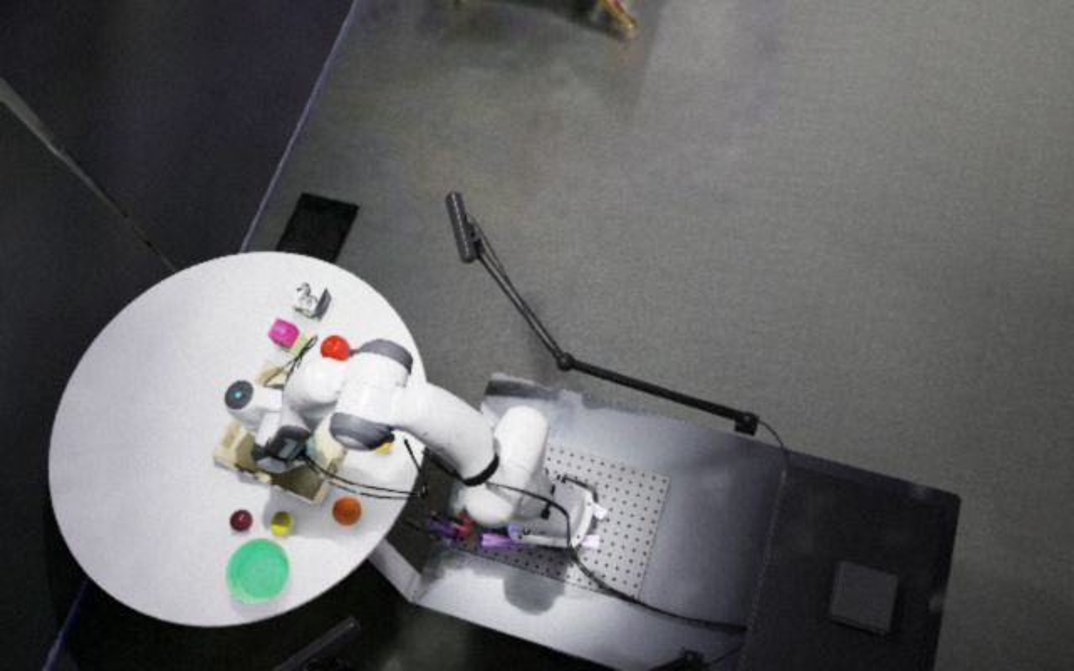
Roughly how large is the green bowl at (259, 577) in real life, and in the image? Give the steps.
Real size ≈ 15.0 cm
Edges: (257, 538), (257, 603)
Size in the image = 603 − 538 = 65 px
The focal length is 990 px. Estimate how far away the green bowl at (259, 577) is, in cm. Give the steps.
Distance from the camera = focal length × real size / size in the image = 990 × 15.0 / 65 = 228.5 cm
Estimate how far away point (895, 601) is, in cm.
211.0
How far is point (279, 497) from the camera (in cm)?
246.4
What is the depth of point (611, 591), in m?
2.229
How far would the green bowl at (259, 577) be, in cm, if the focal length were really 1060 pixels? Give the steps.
Distance from the camera = focal length × real size / size in the image = 1060 × 15.0 / 65 = 244.6 cm
